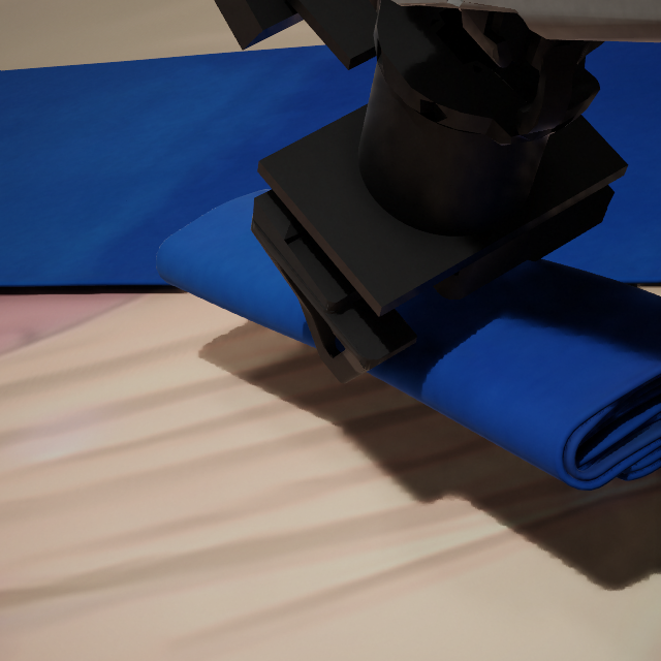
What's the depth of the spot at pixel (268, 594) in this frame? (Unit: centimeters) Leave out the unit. 70.1
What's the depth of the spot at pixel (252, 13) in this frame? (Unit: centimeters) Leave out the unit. 67.1
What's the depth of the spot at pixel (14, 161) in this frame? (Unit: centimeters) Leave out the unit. 118.2
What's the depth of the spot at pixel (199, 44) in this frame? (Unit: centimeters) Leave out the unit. 131.5
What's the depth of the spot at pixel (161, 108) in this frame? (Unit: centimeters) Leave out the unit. 119.4
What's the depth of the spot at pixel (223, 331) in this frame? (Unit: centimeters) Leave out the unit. 91.3
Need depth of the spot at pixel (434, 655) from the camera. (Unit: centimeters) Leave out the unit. 64.6
